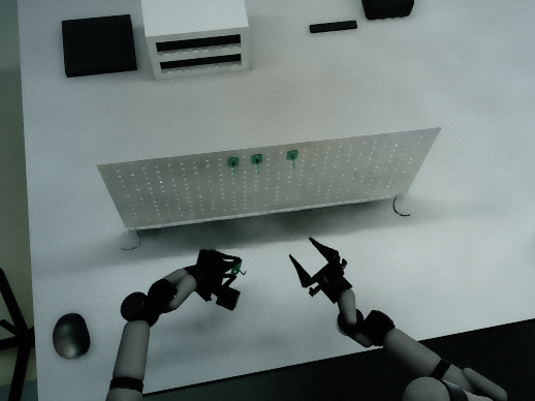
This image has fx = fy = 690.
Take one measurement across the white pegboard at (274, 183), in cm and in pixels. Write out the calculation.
True size ≈ 71.9 cm
Opposite edges: (112, 201), (420, 167)
Apparent size = √((420 − 112)² + (201 − 167)²) = 310 px
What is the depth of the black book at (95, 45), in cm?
182.7
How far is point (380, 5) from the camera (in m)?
1.977
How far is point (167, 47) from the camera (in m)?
1.781
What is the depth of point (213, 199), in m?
1.636
